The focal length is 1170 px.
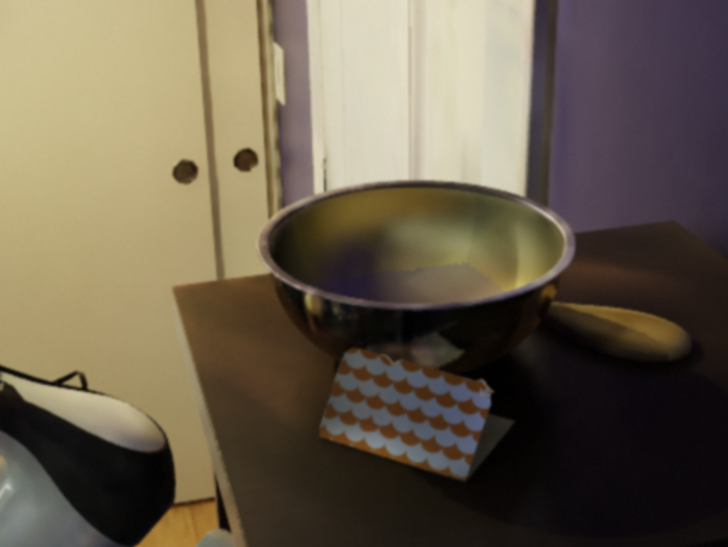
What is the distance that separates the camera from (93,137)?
2.610m

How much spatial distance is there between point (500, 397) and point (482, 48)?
783 millimetres

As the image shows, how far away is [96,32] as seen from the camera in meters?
2.517

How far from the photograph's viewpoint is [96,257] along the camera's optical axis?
2.729 m

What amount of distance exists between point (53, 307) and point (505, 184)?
168.5cm

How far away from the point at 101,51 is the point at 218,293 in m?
1.834

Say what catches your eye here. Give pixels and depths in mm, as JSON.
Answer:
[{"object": "wooden spoon", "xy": [578, 320], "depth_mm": 766}, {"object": "silver metal bowl", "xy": [335, 281], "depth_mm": 800}]

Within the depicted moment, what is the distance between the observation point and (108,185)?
266.5 centimetres

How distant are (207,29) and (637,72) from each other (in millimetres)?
1748

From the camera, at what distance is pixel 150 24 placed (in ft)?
8.337

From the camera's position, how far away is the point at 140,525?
2.237 feet

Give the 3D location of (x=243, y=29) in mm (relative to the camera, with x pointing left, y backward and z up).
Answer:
(272, -2640, 553)

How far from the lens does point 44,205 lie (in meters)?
2.644

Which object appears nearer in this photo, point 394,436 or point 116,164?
point 394,436

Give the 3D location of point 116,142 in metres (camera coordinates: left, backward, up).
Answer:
(0.561, -2.628, 0.297)

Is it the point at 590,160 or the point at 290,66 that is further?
the point at 290,66

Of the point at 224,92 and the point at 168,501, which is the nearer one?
the point at 168,501

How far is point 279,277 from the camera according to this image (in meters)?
0.680
